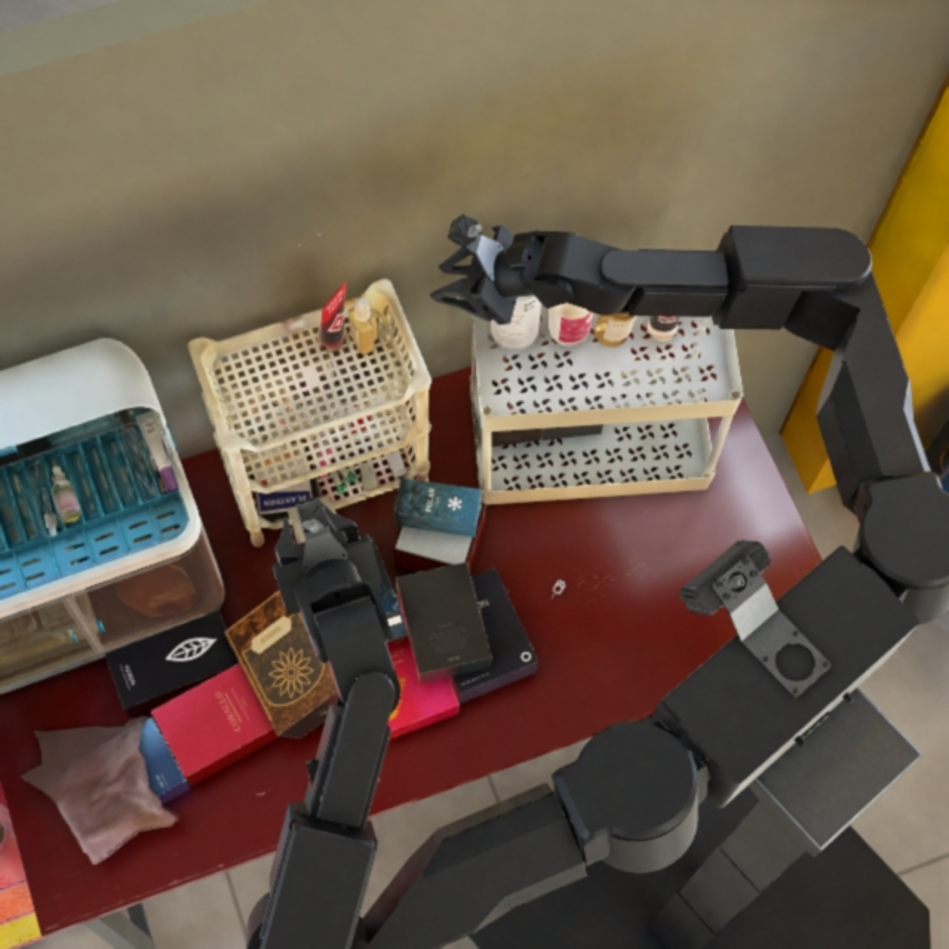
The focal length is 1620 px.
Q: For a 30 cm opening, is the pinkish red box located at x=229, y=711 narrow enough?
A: Yes.
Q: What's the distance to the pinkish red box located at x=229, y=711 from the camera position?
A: Around 221 cm.
